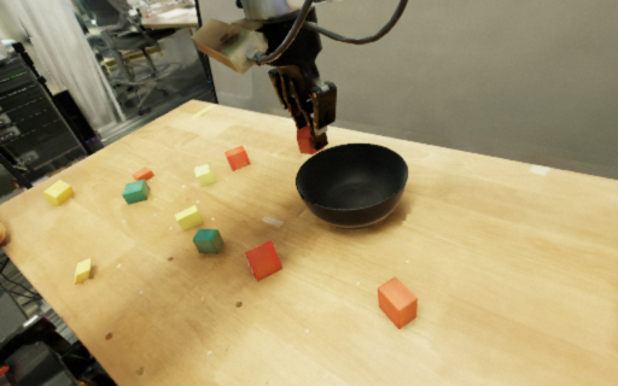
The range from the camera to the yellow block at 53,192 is seventy-one centimetres.
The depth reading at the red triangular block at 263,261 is forty-eight centimetres.
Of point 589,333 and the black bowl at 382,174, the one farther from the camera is the black bowl at 382,174.
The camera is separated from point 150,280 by fifty-one centimetres.
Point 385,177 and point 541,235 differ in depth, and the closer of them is point 541,235.
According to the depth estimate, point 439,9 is seventy-eight centimetres from the camera.
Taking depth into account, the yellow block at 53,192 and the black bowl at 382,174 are sixty-six centimetres apart.
